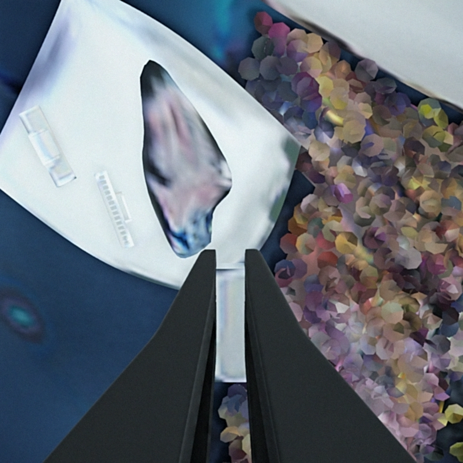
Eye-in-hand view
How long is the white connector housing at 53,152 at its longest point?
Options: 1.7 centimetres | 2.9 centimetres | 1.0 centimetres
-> 2.9 centimetres
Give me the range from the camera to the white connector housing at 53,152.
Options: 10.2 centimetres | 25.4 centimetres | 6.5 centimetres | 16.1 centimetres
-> 16.1 centimetres
